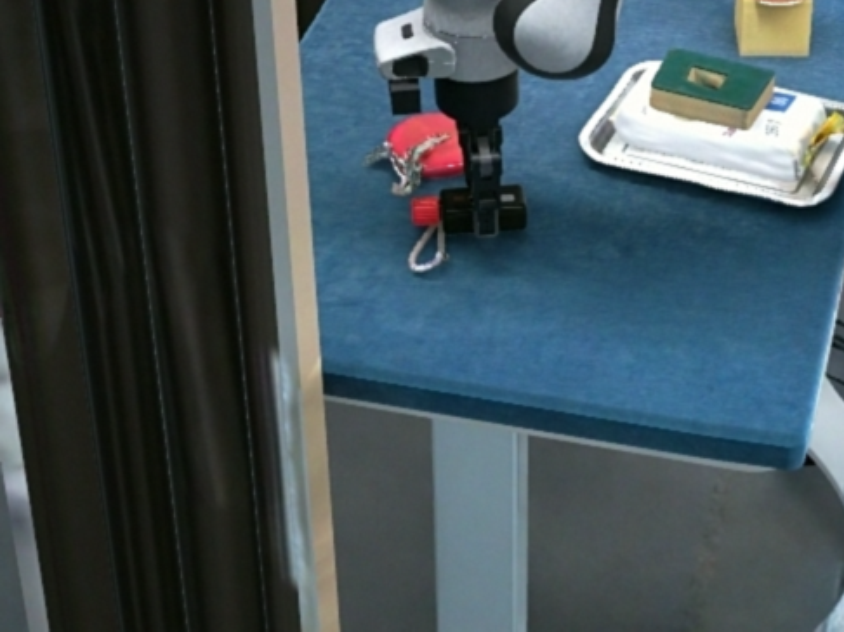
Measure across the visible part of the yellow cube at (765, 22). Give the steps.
Actual size ≈ 8.0 cm
Opposite edges: (734, 20), (810, 26)
Size in pixels = √((810 − 734)² + (26 − 20)²) = 76 px
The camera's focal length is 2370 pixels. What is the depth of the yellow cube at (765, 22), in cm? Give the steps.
Distance = focal length × actual size ÷ size in pixels = 2370 × 8.0 ÷ 76 = 249.5 cm
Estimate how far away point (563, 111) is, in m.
2.337
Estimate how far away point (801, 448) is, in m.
1.956
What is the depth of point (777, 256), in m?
2.149
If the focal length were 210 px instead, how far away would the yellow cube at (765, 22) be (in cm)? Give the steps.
Distance = focal length × actual size ÷ size in pixels = 210 × 8.0 ÷ 76 = 22.1 cm
